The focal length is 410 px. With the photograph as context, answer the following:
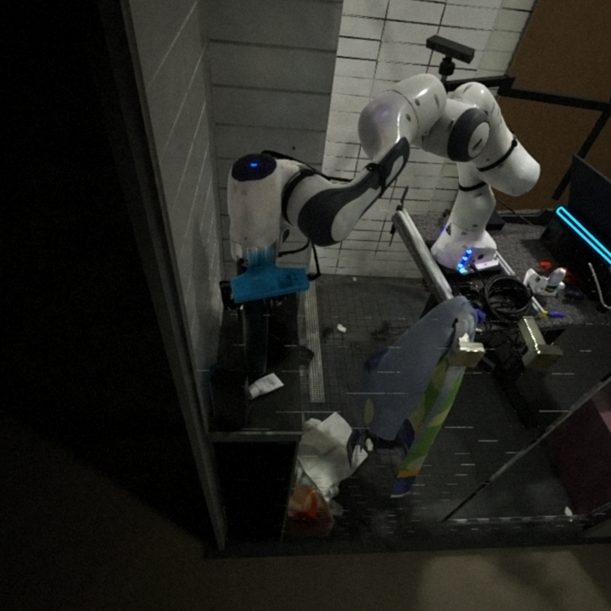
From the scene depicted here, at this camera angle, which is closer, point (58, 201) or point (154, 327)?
point (58, 201)

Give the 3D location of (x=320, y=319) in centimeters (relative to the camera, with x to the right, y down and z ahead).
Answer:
(8.8, 8.2, 238.4)

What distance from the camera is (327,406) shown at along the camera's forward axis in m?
2.00

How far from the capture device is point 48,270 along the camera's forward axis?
1136 mm

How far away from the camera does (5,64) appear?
2.535 feet

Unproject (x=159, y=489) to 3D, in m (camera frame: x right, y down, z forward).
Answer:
(-0.615, 0.778, 1.727)

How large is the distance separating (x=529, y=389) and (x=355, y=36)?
6.334ft

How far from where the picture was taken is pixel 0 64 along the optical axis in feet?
2.53

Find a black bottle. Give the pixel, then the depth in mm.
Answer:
[237, 410], 846 mm

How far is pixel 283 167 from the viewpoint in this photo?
661 millimetres

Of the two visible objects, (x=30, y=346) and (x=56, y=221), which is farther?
(x=30, y=346)

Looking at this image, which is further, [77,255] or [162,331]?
[77,255]

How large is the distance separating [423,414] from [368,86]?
1.47m

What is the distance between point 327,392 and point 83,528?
1168 mm

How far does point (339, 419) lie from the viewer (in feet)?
6.32

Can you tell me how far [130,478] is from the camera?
1747 millimetres

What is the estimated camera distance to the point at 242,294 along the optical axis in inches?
27.26

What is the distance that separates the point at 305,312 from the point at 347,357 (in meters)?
0.38
